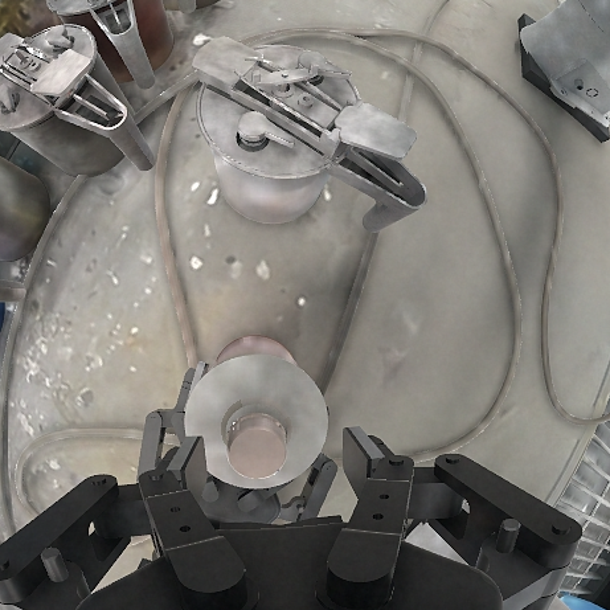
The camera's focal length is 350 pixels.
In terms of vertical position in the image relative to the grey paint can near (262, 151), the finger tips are further down.
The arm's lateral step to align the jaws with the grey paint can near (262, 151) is 0.5 cm to the left.
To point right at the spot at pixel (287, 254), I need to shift 2.0 cm to the right and 11.5 cm up.
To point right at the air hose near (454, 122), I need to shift 22.6 cm to the right and 28.8 cm up.
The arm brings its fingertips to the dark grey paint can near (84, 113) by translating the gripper 14.3 cm to the left, 21.6 cm up and 7.7 cm forward.
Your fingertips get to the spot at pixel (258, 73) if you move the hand 0.7 cm to the left, 19.7 cm up and 2.6 cm forward.
